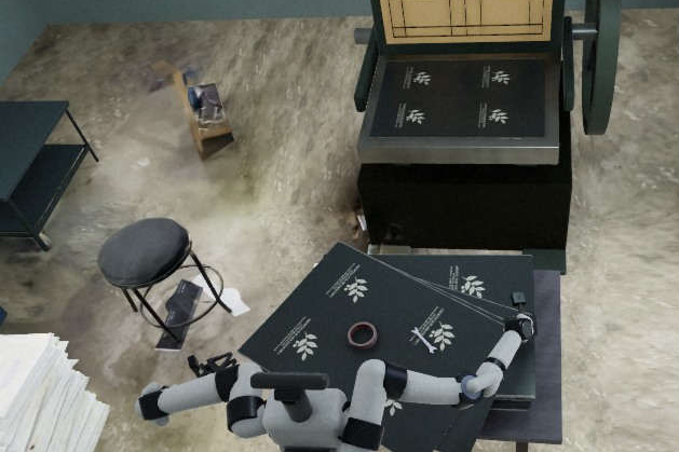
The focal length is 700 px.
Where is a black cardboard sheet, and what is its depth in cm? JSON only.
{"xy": [517, 92], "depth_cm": 311.4}
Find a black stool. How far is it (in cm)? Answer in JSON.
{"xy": [138, 250], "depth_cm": 316.2}
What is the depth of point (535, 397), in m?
2.22
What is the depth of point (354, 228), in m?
3.83
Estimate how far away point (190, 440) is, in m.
3.12
